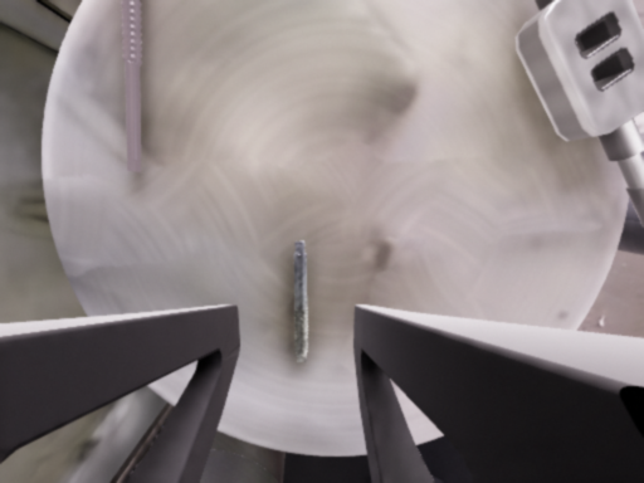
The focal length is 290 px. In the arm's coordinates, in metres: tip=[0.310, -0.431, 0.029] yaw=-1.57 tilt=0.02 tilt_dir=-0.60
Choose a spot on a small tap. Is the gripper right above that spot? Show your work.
Small tap: at (302, 303)
Where the gripper would land: (302, 289)
Gap right in the picture ~ 0.000 m
Gap up in the picture ~ -0.005 m
Picture right, in the arm's axes = (cos(yaw), sin(yaw)) = (cos(-1.57), sin(-1.57)) = (0.001, -1.000)
Picture up, in the arm's axes = (-sin(yaw), cos(yaw)) = (1.000, 0.001)
Move = gap right * picture right + gap up * picture up = 0.000 * (0.001, -1.000) + (-0.005) * (1.000, 0.001) = (-0.005, 0.000) m
New position = tip + move = (0.310, -0.431) + (-0.005, 0.000) = (0.305, -0.431) m
Length of the move = sqrt((-0.005)**2 + 0.000**2) = 0.005 m
Lined up (within 0.02 m)? 0.005 < 0.02, so yes
